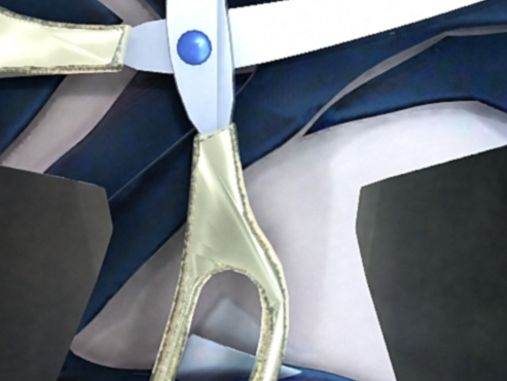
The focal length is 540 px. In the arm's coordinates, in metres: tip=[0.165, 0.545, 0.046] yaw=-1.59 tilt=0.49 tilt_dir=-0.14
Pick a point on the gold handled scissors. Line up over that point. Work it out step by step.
Gold handled scissors: at (207, 97)
Going straight down, the gripper lands at: (230, 176)
Offset right in the image ≈ -0.006 m
Offset up in the image ≈ 0.021 m
Image right, in the arm's axes = (cos(yaw), sin(yaw)) = (cos(-1.59), sin(-1.59)) = (-0.019, -1.000)
Image up, in the arm's axes = (-sin(yaw), cos(yaw)) = (1.000, -0.019)
Move = offset right × image right + offset up × image up = -0.006 × (-0.019, -1.000) + 0.021 × (1.000, -0.019) = (0.021, 0.006) m
Target = tip + move = (0.165, 0.545) + (0.021, 0.006) = (0.186, 0.551) m
Length of the move = √(0.021² + 0.006²) = 0.022 m
Lined up before moving (within 0.02 m)? 0.022 ≥ 0.02, so no
